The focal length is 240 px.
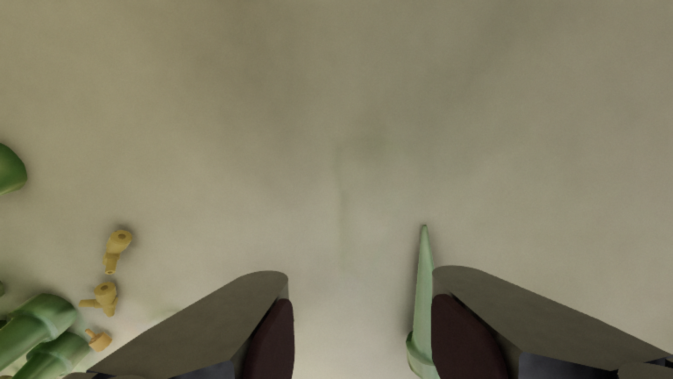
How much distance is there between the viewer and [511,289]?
3.02 inches

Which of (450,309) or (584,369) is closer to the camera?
(584,369)

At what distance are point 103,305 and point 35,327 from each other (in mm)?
38

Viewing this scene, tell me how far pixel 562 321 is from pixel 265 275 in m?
0.089

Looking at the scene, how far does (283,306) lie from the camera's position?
0.247 feet

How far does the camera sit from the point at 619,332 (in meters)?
0.056

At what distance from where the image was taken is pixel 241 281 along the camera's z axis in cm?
8.9

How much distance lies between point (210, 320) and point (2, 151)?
156mm

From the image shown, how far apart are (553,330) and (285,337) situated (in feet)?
0.234

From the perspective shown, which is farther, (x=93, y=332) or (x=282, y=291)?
(x=93, y=332)

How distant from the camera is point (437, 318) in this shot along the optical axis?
81 mm

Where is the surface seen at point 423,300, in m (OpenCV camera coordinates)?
(0.053, 0.068, 0.149)

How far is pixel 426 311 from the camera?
149 millimetres

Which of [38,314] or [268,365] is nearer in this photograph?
[268,365]

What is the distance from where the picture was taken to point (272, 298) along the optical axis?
0.076 meters

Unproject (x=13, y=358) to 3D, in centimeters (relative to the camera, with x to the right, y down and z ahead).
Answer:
(-18.8, 9.8, 14.2)

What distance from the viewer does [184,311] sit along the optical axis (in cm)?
7.1
